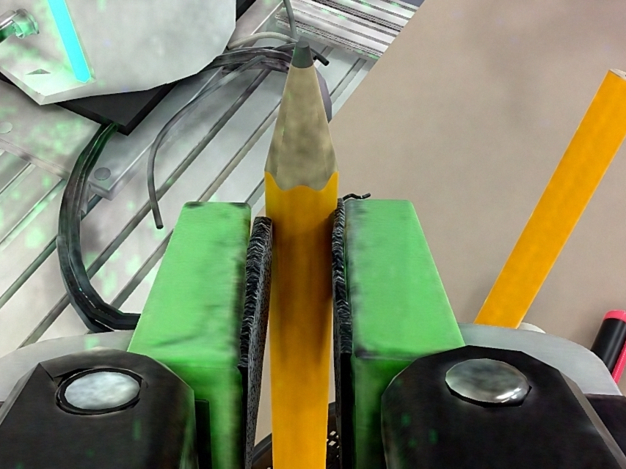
> What's the camera depth reading for the yellow pencil at (571, 202)? Use centimetres. A rough figure will do. Don't use digits.
fifteen centimetres
> How far away from the viewer does point (352, 195) sit? Use centimetres. A rough figure will do. Don't use digits.
ten centimetres
> Which of point (530, 308) or point (536, 64) is the shorter distance from the camera?
point (530, 308)
